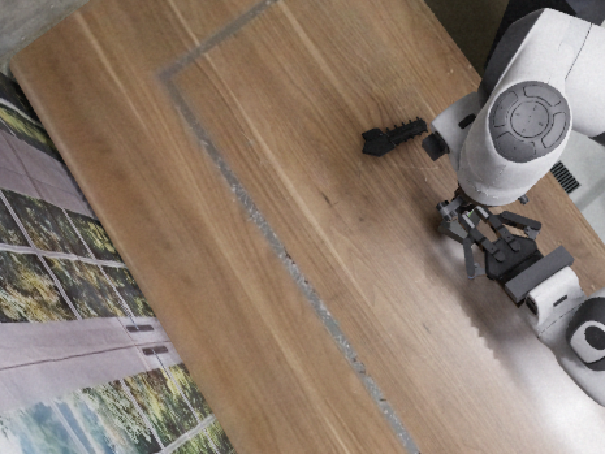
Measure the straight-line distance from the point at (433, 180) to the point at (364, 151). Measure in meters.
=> About 0.132 meters.
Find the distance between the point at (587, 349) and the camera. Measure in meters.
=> About 0.794 meters.
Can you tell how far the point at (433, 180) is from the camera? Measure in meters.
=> About 1.142 meters.
